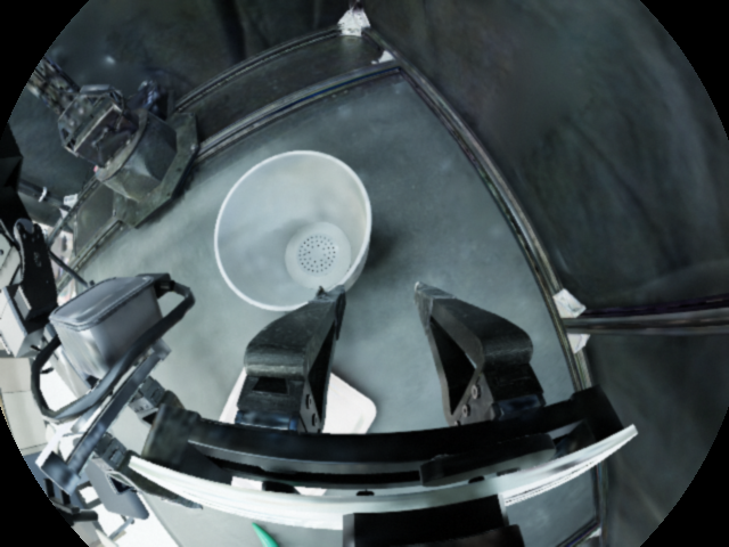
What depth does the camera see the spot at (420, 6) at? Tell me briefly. The spot at (420, 6) has a depth from the camera of 219 mm.
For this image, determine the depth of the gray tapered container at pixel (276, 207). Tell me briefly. Along the camera's viewing axis, the gray tapered container at pixel (276, 207) is 252 mm out.
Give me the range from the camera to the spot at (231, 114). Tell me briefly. In camera coordinates, the spot at (231, 114) has a depth of 342 mm.
